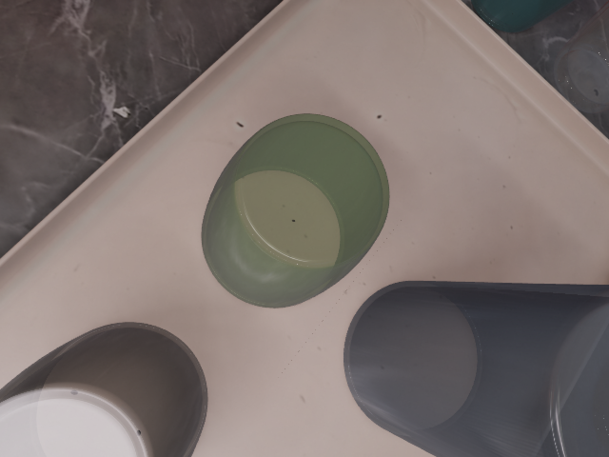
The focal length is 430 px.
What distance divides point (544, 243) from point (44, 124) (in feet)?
0.967

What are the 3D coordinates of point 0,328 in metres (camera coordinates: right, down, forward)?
(-0.139, 0.046, 0.203)

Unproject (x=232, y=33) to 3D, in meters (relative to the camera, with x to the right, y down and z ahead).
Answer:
(-0.042, -0.114, 0.255)

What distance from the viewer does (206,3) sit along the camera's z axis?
25.5 centimetres

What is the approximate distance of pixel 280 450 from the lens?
0.713 ft

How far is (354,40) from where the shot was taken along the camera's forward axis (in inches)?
10.47

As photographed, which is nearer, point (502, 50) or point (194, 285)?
point (194, 285)

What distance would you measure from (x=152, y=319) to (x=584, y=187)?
279 mm

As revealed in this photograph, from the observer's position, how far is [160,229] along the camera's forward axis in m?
0.224

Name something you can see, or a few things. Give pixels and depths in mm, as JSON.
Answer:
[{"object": "green glass", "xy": [286, 206], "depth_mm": 139}]

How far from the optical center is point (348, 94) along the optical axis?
0.849 feet

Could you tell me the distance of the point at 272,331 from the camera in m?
0.226

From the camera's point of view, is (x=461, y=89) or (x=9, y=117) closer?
(x=9, y=117)

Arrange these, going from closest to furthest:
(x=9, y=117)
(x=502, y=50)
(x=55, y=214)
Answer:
(x=55, y=214) → (x=9, y=117) → (x=502, y=50)

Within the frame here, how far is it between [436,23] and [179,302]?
23.5cm

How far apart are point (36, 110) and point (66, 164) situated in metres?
0.032

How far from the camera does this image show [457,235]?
0.844 ft

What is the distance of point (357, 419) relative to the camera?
0.227m
